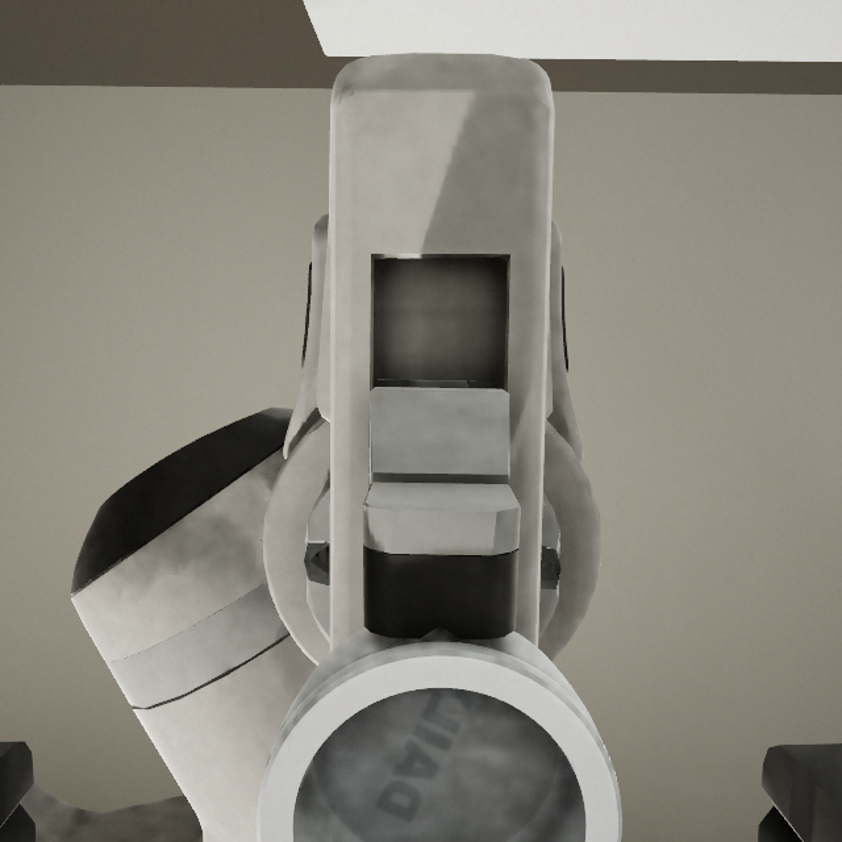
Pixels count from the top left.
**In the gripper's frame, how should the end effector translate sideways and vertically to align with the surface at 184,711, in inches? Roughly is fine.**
3 left, then 3 down

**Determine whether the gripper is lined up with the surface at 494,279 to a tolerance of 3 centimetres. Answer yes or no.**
No

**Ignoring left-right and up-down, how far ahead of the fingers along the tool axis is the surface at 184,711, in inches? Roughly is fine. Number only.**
7

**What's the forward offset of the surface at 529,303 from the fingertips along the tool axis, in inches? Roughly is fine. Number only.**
2

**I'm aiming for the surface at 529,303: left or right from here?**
right

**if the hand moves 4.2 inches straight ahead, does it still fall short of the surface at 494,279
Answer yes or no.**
No

